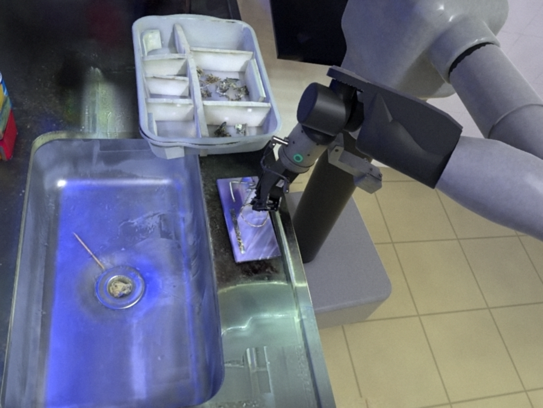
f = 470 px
In this image, the depth of the sink drain strainer near (116, 286) is roughly 35.7 inches.
The depth of the white divided tub near (164, 97) exceeds that of the red sponge holder near (9, 129) by 6.6 inches.
In the comparison between the flat rectangular panel near (253, 240) and pixel (162, 17), the closer to the camera is the flat rectangular panel near (253, 240).
The vector from the flat rectangular panel near (253, 240) to pixel (186, 246) has a length of 7.7 inches.
The estimated distance from the red sponge holder near (9, 129) to pixel (322, 321) is 44.4 inches.
The distance from the camera to the thin flat bar near (235, 223) is 33.2 inches.
From the lens, pixel (405, 154) is about 23.1 inches away.
